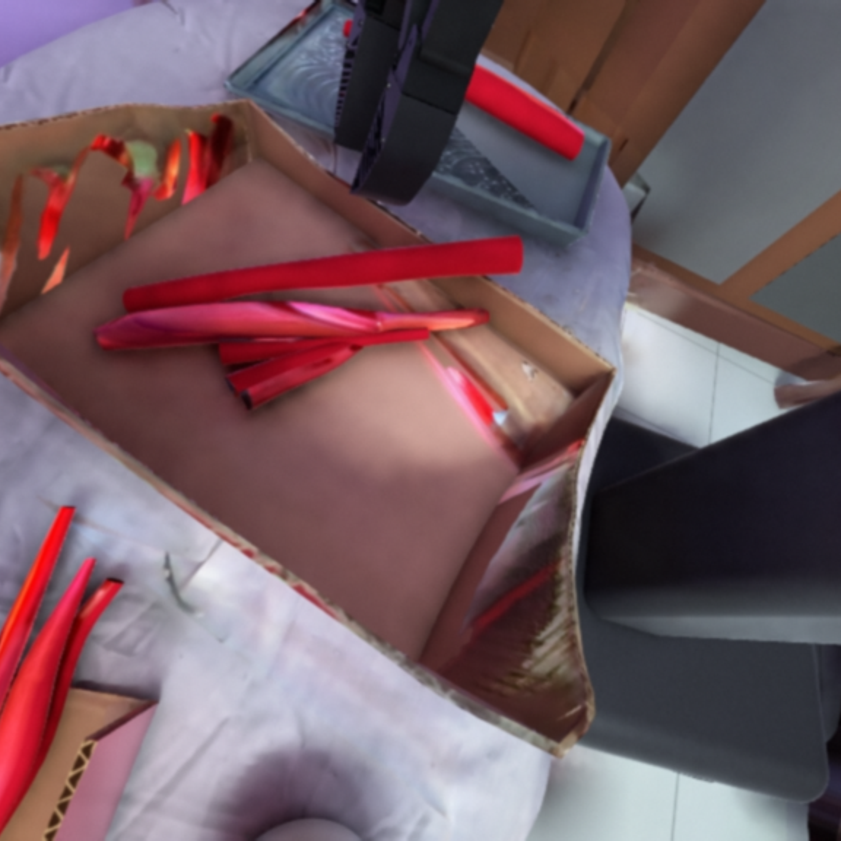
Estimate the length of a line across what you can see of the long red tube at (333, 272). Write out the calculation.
Real size ≈ 25.2 cm
Opposite edges: (122, 294), (522, 253)
Apparent size = √((522 − 122)² + (294 − 253)²) = 402 px
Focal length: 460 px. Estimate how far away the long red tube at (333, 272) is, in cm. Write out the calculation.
Distance = focal length × real size ÷ apparent size = 460 × 25.2 ÷ 402 = 28.8 cm
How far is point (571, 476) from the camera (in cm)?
27.4
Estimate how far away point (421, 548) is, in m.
0.28
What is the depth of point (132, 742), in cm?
19.6
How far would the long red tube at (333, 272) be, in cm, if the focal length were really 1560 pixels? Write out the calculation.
Distance = focal length × real size ÷ apparent size = 1560 × 25.2 ÷ 402 = 97.8 cm
